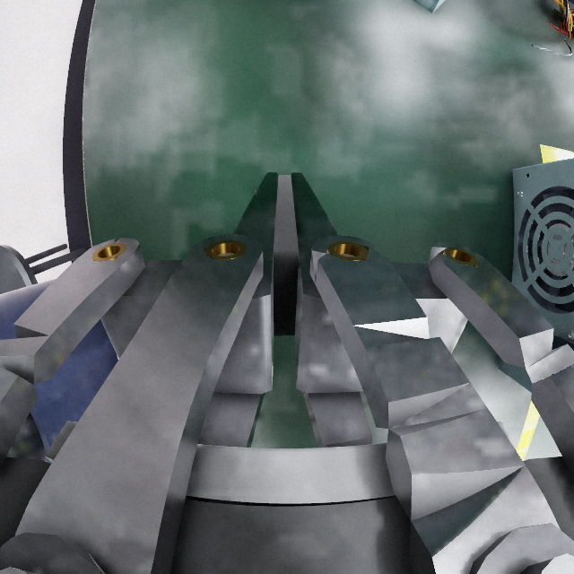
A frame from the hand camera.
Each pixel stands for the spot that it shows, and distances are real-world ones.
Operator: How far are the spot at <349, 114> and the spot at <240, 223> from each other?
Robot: roughly 5.3 in
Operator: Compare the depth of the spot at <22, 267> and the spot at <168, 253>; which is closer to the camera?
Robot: That would be the spot at <168, 253>.
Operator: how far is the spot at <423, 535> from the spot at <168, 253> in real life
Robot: approx 6.9 in
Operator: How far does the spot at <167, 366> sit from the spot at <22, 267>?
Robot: The distance is about 27.8 in.
